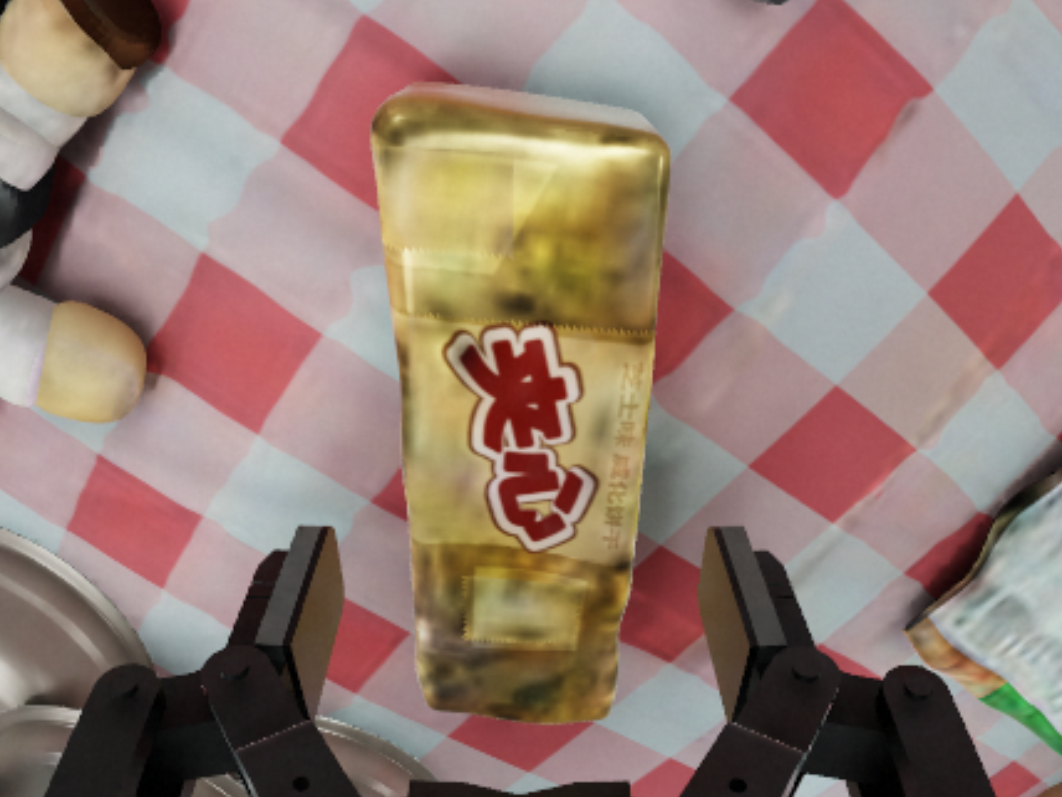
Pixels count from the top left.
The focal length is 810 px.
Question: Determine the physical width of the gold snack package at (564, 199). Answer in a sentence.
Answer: For the gold snack package at (564, 199), the width is 54mm.

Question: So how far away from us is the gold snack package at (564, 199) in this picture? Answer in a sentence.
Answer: From the lens, the gold snack package at (564, 199) is about 154mm away.

